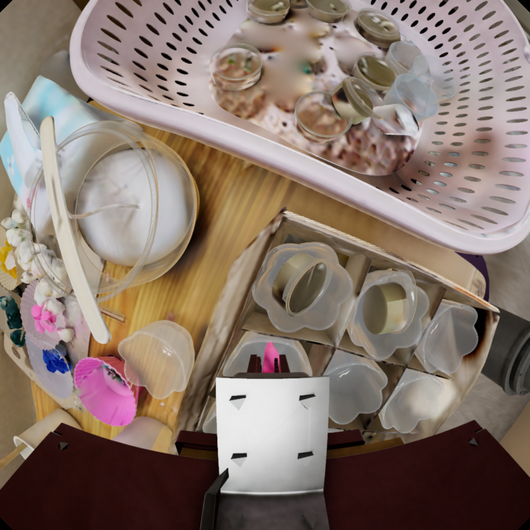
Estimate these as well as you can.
1. is it lined up with the round translucent container at 141,232 within 2 inches or not
(A) No
(B) Yes
A
2. gripper to the pink plastic basket at 379,160: go left or go right?
(A) right
(B) left
A
3. Lining up with the small clear round cup at 233,73 — what's the left/right and up/down move for the gripper?
(A) left by 1.1 inches; up by 8.5 inches
(B) right by 1.1 inches; down by 8.5 inches
(C) left by 1.1 inches; down by 8.5 inches
(D) right by 1.1 inches; up by 8.5 inches
A
4. Seen from my wrist camera, is the pink plastic basket at 379,160 above or below my line, and how far?
(A) down by 5.7 inches
(B) up by 5.7 inches
B
